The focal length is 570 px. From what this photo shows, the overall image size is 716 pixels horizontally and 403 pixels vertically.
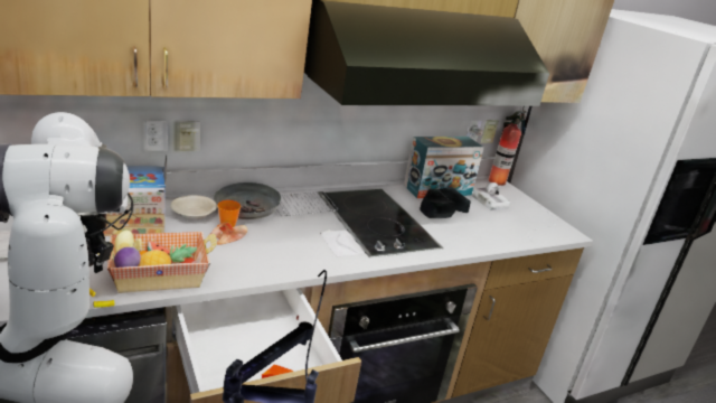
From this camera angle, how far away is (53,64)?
145.8cm

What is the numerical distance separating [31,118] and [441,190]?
154.9cm

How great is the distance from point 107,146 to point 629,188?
1.962m

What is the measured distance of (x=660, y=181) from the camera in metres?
2.114

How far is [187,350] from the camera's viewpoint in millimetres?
1537

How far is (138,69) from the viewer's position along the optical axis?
1551 mm

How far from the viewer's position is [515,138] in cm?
260.1

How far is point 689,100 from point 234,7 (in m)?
1.580

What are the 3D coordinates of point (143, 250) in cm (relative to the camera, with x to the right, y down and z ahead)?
(-64.5, 14.7, 170.3)

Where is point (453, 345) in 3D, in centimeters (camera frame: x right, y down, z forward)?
(38.2, 57.4, 225.5)

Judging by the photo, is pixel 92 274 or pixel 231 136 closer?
pixel 92 274

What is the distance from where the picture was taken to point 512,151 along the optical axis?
2634 millimetres

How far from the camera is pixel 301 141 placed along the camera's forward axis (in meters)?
2.272

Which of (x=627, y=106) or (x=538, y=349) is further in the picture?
(x=538, y=349)

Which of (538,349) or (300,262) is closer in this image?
(300,262)

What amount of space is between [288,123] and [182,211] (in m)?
0.521

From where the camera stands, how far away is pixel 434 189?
242.7 cm
